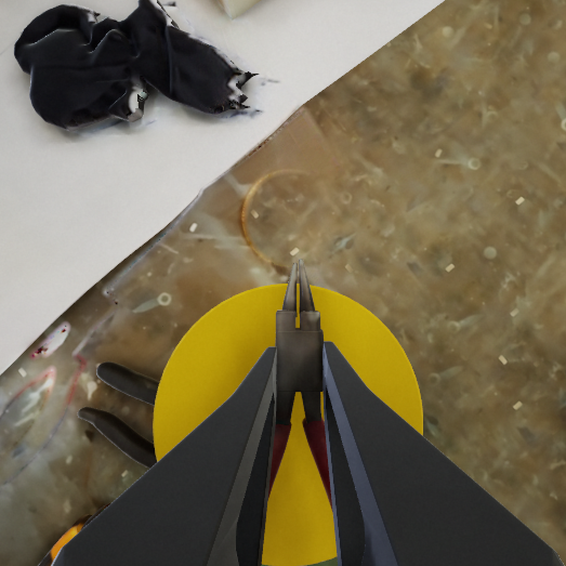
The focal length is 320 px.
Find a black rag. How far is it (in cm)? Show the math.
Pixel: (54, 47)
Edges: (25, 73), (220, 49)
Size in pixels = √((220 − 25)² + (73 − 49)²) = 196 px
True size ≈ 15.8 cm
Depth = focal length × true size ÷ size in pixels = 320 × 15.8 ÷ 196 = 25.8 cm
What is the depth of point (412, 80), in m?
0.28
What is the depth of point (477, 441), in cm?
26.1
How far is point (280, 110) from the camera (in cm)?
27.6
